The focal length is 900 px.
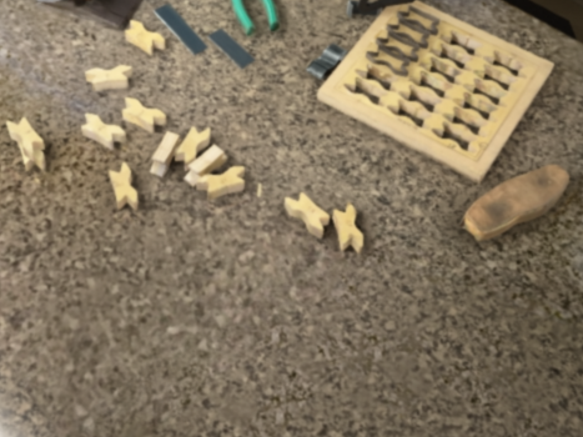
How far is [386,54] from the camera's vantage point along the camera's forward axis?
46.31 inches

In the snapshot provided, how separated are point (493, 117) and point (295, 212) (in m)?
0.286

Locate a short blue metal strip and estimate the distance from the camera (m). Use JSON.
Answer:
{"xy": [241, 55], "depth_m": 1.180}

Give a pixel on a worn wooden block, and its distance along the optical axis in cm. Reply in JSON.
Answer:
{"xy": [517, 201], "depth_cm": 105.1}

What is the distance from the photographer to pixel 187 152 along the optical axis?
42.22 inches

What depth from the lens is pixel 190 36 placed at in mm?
1192

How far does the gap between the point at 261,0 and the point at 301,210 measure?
13.59 inches

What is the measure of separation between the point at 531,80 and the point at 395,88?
174 mm

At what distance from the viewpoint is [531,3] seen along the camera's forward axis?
229.2 centimetres

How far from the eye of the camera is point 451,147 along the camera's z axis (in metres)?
1.102

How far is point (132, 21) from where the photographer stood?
1.179 metres

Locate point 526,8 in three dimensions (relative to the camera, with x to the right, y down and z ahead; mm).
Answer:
(584, -526, 2281)

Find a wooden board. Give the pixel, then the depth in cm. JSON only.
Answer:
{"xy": [403, 36], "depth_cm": 119.3}

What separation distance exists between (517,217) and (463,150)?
0.108m

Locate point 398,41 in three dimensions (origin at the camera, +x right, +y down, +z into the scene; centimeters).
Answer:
(14.1, -23.2, 118.9)

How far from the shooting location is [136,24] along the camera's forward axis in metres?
1.177

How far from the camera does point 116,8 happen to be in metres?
1.205
